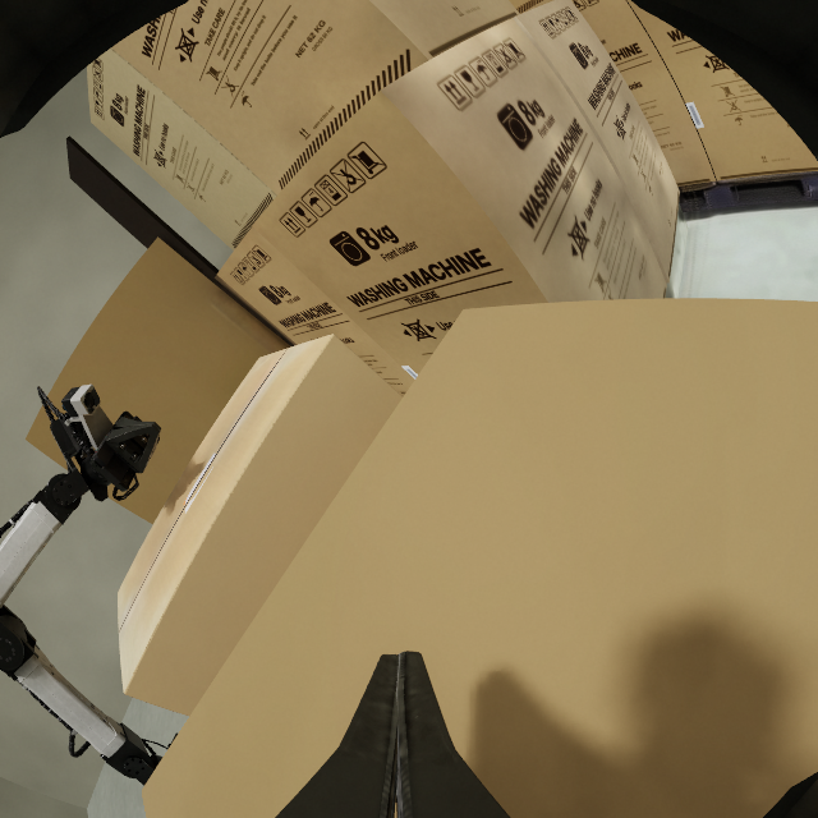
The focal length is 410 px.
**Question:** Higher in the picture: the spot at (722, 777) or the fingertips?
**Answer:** The fingertips.

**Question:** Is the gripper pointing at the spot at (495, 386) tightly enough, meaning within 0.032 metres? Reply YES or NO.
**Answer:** NO.

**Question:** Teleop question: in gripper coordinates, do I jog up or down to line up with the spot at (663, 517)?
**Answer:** Up.

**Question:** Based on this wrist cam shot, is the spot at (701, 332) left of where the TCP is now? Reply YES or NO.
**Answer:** NO.

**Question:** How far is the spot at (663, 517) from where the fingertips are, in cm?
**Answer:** Around 9.6 centimetres.

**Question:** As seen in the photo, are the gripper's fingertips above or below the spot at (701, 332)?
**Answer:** Below.

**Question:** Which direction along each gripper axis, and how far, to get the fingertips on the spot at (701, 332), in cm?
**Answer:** Right 12.6 centimetres / up 7.1 centimetres / forward 8.5 centimetres.

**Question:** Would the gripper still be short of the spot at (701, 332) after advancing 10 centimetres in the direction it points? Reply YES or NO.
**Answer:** NO.

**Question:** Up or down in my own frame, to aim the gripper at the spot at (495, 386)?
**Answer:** Up.

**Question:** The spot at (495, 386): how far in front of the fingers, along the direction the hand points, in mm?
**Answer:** Around 150 millimetres.

